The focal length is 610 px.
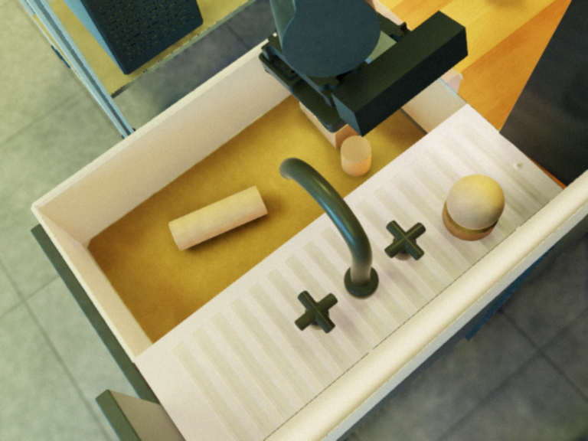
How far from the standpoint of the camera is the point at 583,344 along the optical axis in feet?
3.111

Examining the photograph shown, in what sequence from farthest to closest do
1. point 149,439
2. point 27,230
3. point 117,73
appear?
point 27,230, point 117,73, point 149,439

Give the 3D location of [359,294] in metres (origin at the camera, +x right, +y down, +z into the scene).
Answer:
(0.048, 0.054, 0.448)

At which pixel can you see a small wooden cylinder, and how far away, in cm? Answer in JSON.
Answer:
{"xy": [356, 151], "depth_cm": 57.4}

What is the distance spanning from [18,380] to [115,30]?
0.588 m

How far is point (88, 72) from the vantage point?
0.908 m

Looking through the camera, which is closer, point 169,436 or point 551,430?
point 169,436

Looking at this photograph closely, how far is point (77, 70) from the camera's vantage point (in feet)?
2.897

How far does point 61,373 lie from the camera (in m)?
1.010

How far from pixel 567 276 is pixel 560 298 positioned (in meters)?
0.040

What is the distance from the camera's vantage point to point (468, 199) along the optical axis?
0.432 metres

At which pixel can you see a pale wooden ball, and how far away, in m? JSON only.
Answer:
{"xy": [470, 212], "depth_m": 0.432}

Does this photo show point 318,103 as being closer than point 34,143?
Yes

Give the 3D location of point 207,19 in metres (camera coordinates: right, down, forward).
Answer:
(-0.147, -0.339, 1.035)

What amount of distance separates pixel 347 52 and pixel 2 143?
102.5cm

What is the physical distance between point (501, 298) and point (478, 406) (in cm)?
27.7

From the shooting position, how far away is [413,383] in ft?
3.120

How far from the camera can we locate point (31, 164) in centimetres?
116.4

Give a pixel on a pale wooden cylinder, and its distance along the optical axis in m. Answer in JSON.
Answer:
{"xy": [230, 218], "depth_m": 0.567}

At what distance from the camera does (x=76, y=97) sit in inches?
47.69
